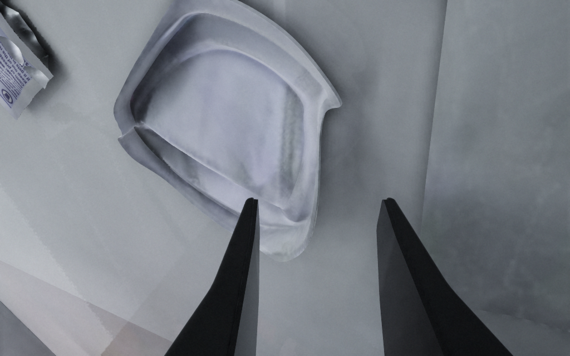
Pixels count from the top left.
Need depth of the dented white container located at column 202, row 91 from the camera.
Options: 3.6 cm | 6.5 cm | 21.6 cm | 11.9 cm
11.9 cm

Of pixel column 131, row 44 and pixel column 460, row 188, which one is farther from the camera?
Options: pixel column 131, row 44 | pixel column 460, row 188
pixel column 131, row 44

What's the camera depth reading for pixel column 177, row 74?
Options: 5.8 cm | 11.9 cm
11.9 cm

